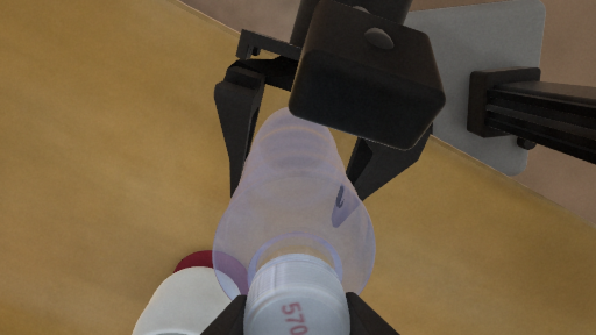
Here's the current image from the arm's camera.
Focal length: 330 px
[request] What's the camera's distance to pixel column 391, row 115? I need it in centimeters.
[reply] 9 centimeters.
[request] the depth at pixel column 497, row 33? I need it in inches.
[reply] 32 inches from the camera.
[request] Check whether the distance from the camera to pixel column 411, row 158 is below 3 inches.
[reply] no
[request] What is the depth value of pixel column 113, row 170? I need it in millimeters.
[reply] About 336 millimeters from the camera.
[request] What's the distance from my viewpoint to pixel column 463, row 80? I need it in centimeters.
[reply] Looks like 85 centimeters.
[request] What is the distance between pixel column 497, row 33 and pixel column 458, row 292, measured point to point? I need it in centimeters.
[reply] About 71 centimeters.
